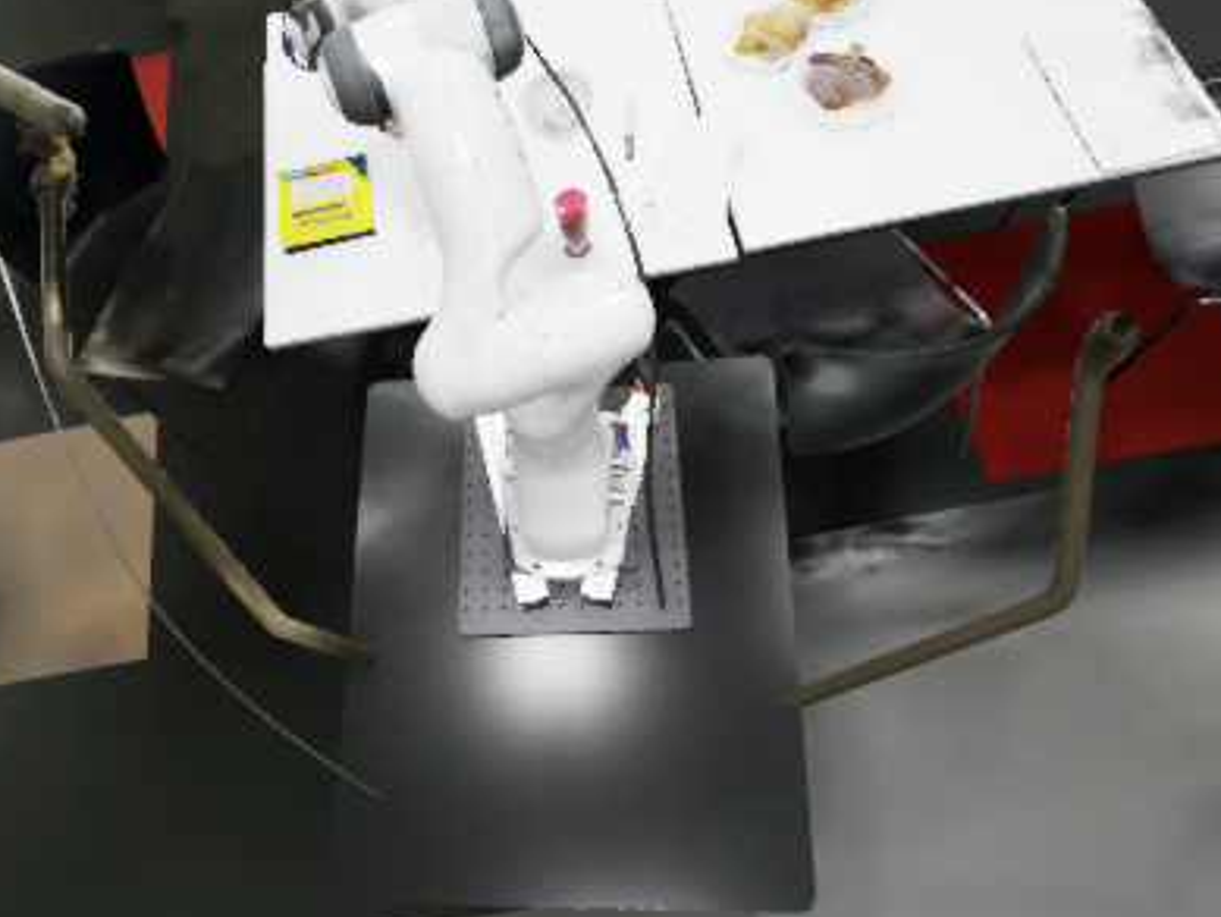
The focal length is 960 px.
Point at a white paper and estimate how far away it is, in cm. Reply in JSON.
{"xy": [695, 155], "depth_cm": 158.5}
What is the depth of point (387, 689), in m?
1.25
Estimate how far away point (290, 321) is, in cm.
155.7
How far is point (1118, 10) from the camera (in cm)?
160.2
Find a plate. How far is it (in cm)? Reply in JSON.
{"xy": [833, 117], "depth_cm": 157.4}
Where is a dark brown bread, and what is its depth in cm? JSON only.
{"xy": [833, 73], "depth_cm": 158.7}
